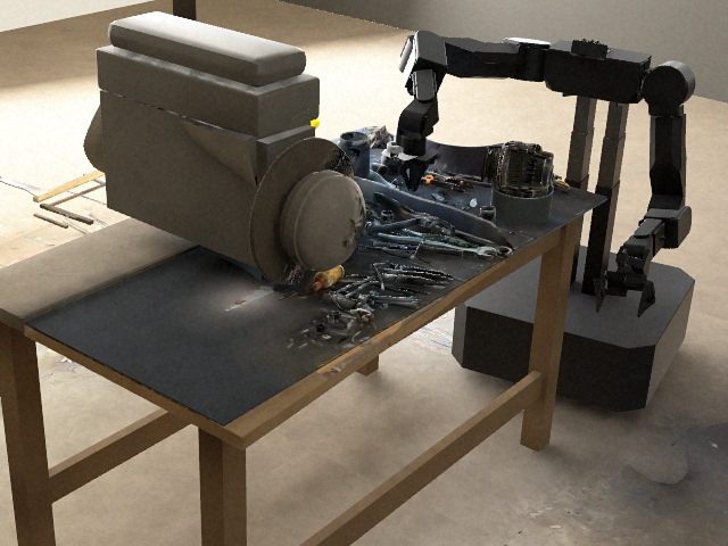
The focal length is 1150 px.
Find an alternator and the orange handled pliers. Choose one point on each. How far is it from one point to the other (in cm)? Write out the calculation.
Alternator: at (534, 170), depth ≈ 266.5 cm
Orange handled pliers: at (424, 180), depth ≈ 291.6 cm
Difference across the image ≈ 23.9 cm
Depth difference = 291.6 - 266.5 = 25.1 cm
Straight-line distance = √(difference across the image² + depth difference²) = √(23.9² + 25.1²) = 34.7 cm
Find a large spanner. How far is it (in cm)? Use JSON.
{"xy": [478, 255], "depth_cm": 253.8}
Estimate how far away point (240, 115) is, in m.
2.20
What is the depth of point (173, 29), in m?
2.34
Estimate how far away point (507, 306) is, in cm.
339.3
